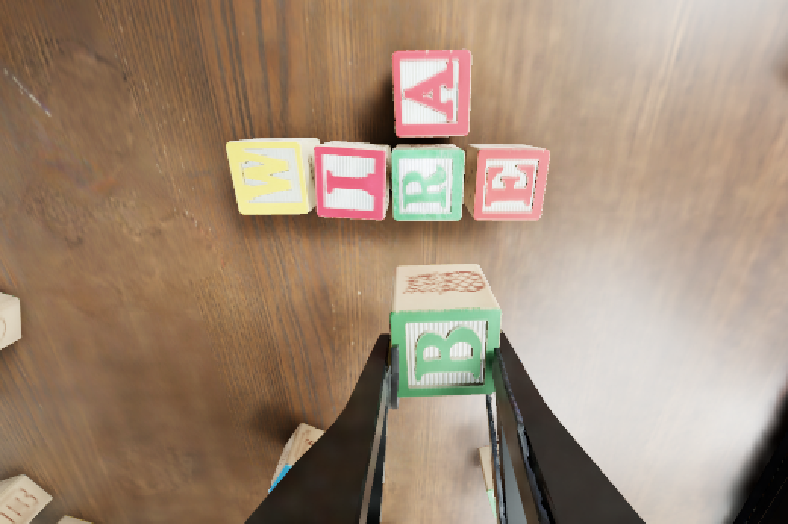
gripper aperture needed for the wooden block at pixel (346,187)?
about 3.0 cm

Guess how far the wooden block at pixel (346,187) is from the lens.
about 13.7 cm

